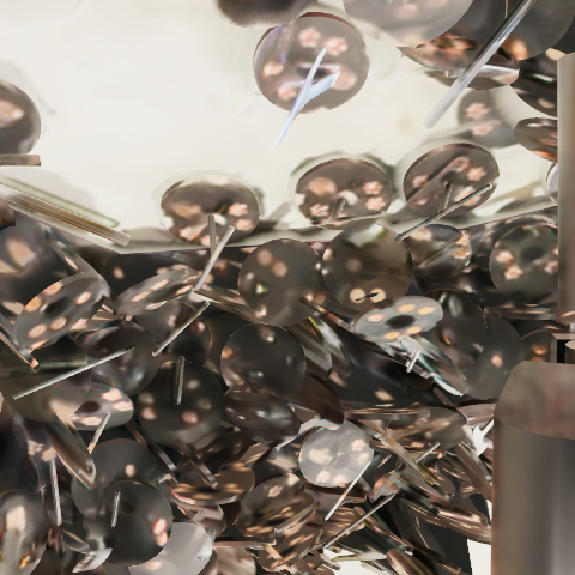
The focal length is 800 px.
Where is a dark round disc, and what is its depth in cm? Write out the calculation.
Position in the image: (352, 205)
Opposite edges: (294, 194), (392, 194)
Span in pixels = 392 - 294 = 98 px
Physical span ~ 2.5 cm
Distance = focal length * physical span / span in pixels = 800 * 2.5 / 98 = 20.4 cm
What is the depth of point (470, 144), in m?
0.200
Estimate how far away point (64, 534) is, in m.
0.240
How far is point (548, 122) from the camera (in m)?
0.176
